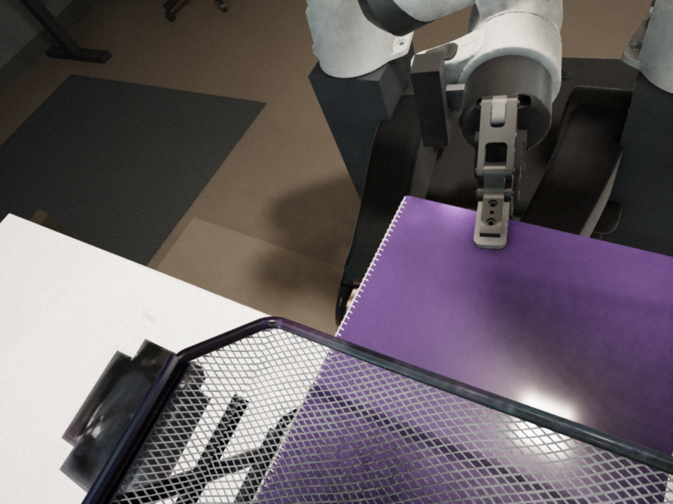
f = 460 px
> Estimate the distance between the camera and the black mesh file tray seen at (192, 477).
252 millimeters
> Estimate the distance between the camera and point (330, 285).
1363 millimeters
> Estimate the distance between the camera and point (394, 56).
754 millimeters
